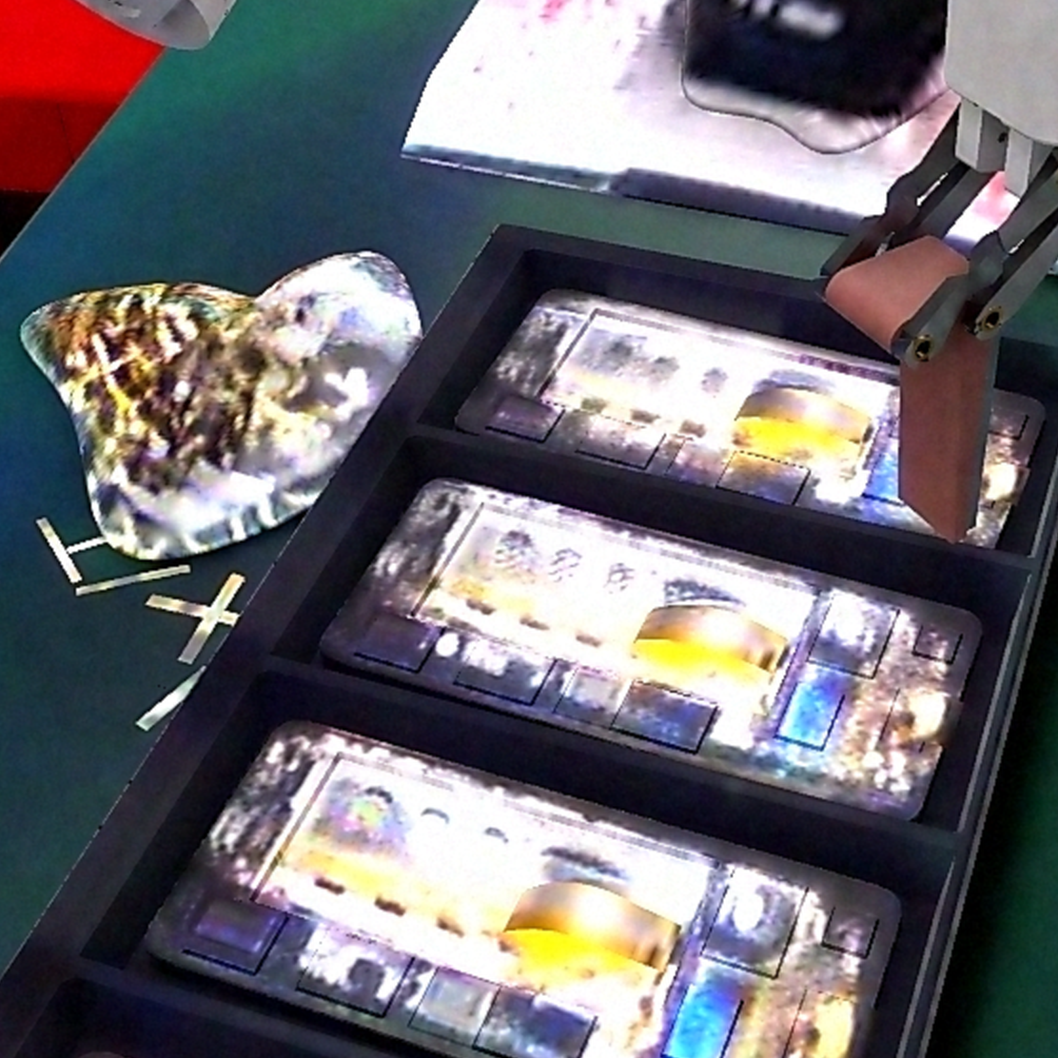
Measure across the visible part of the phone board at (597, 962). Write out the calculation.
True size: about 15.9 cm
Edges: (198, 847), (871, 1041)
Size in the image = sqrt((871 - 198)^2 + (1041 - 847)^2) = 700 px
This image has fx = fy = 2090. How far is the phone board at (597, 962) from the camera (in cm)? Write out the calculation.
Distance from the camera = focal length * true size / size in the image = 2090 * 15.9 / 700 = 47.5 cm
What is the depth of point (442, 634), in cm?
53.9
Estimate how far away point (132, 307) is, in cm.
70.6
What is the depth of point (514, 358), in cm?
62.7
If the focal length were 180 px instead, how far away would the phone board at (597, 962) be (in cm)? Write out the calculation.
Distance from the camera = focal length * true size / size in the image = 180 * 15.9 / 700 = 4.1 cm
